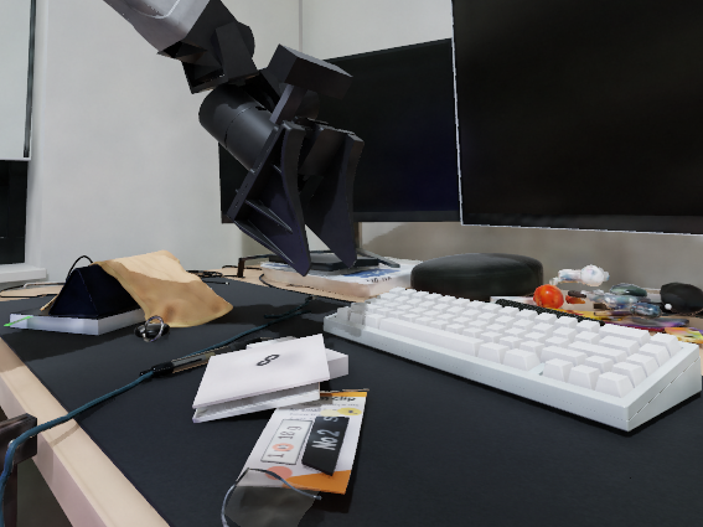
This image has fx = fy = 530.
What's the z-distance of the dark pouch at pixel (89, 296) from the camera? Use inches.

From where the picture was taken, the dark pouch at pixel (89, 296) is about 23.9 inches away.

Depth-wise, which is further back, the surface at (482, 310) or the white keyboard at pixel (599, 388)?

Of the surface at (482, 310) and the white keyboard at pixel (599, 388), the camera is farther from the surface at (482, 310).

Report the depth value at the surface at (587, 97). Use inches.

The distance between the camera and the surface at (587, 97) comes out to 24.7 inches.

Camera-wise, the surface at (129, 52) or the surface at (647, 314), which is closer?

Of the surface at (129, 52) and the surface at (647, 314), the lower depth value goes to the surface at (647, 314).

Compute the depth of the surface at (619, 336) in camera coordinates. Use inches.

From the viewpoint of this photo, the surface at (619, 336) is 17.0 inches away.

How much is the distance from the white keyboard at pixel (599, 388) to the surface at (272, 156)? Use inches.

In the real scene, the white keyboard at pixel (599, 388) and the surface at (272, 156) are separated by 11.2 inches, point to point.

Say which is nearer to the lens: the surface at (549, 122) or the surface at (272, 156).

Of the surface at (272, 156) and the surface at (549, 122), the one nearer the lens is the surface at (272, 156).

